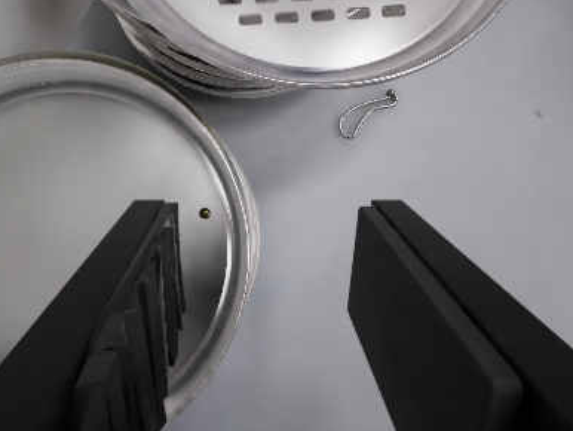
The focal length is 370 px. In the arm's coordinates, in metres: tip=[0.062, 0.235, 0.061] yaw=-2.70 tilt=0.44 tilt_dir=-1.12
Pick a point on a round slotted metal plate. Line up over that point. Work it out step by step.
Round slotted metal plate: pixel (340, 49)
Going straight down, the gripper lands at: (255, 240)
Offset right in the image: about 0.028 m
Offset up in the image: about 0.066 m
Image right, in the arm's axes = (cos(yaw), sin(yaw)) = (cos(-2.70), sin(-2.70)) = (-0.904, -0.427)
Image up, in the arm's axes = (-sin(yaw), cos(yaw)) = (0.427, -0.904)
Move = offset right * image right + offset up * image up = 0.028 * (-0.904, -0.427) + 0.066 * (0.427, -0.904) = (0.003, -0.072) m
Target = tip + move = (0.062, 0.235) + (0.003, -0.072) = (0.065, 0.163) m
Length of the move = sqrt(0.003^2 + (-0.072)^2) = 0.072 m
Lined up already (within 0.02 m)? 0.072 >= 0.02, so no
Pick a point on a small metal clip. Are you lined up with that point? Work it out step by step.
Small metal clip: pixel (392, 92)
Going straight down, the gripper lands at: (255, 240)
Offset right in the image: about 0.083 m
Offset up in the image: about 0.084 m
Image right, in the arm's axes = (cos(yaw), sin(yaw)) = (cos(-2.70), sin(-2.70)) = (-0.904, -0.427)
Image up, in the arm's axes = (-sin(yaw), cos(yaw)) = (0.427, -0.904)
Move = offset right * image right + offset up * image up = 0.083 * (-0.904, -0.427) + 0.084 * (0.427, -0.904) = (-0.039, -0.111) m
Target = tip + move = (0.062, 0.235) + (-0.039, -0.111) = (0.023, 0.124) m
Length of the move = sqrt((-0.039)^2 + (-0.111)^2) = 0.118 m
Lined up (within 0.02 m)? 0.118 >= 0.02, so no
